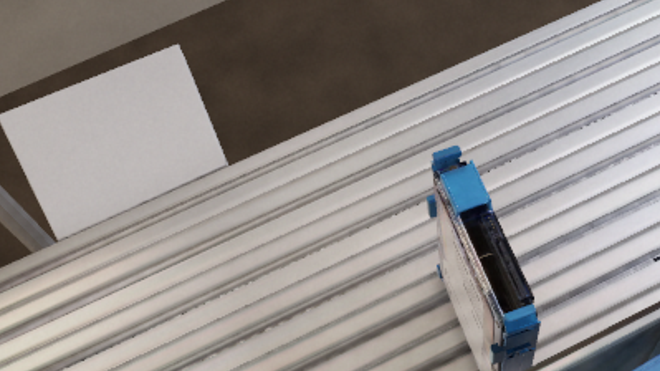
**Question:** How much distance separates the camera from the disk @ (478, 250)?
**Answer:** The depth of the disk @ (478, 250) is 0.45 meters.

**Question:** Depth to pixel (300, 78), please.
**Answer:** Pixel (300, 78) sits 1.75 meters from the camera.

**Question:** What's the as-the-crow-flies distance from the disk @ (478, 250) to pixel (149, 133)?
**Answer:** The actual distance between the disk @ (478, 250) and pixel (149, 133) is close to 0.44 meters.

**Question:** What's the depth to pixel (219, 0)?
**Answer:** From the look of it, pixel (219, 0) is 1.90 meters from the camera.

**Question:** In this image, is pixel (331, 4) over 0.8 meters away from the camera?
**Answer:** yes

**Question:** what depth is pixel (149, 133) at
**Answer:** The z-distance from the camera to pixel (149, 133) is 0.80 meters.

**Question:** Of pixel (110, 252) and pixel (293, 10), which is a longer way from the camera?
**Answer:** In terms of distance to the camera, between pixel (110, 252) and pixel (293, 10) the larger belongs to pixel (293, 10).

